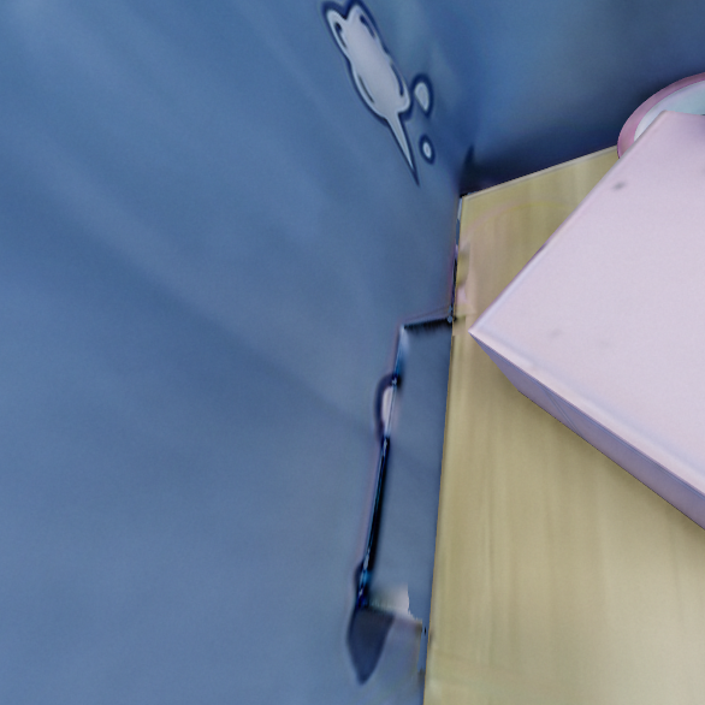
<question>Quick one: pixel (7, 686) or pixel (415, 479), which is farther out from the camera?</question>
<answer>Pixel (415, 479)</answer>
<question>Quick one: pixel (303, 105) or pixel (557, 34), which is farther out from the camera?</question>
<answer>Pixel (557, 34)</answer>
<question>Quick one: pixel (9, 594) or pixel (163, 503), which is farther out from the camera?</question>
<answer>Pixel (163, 503)</answer>
<question>Range to pixel (114, 487)?</question>
<answer>0.116 m</answer>
<question>how far away is pixel (7, 686) from pixel (557, 34)</question>
<answer>0.339 m</answer>
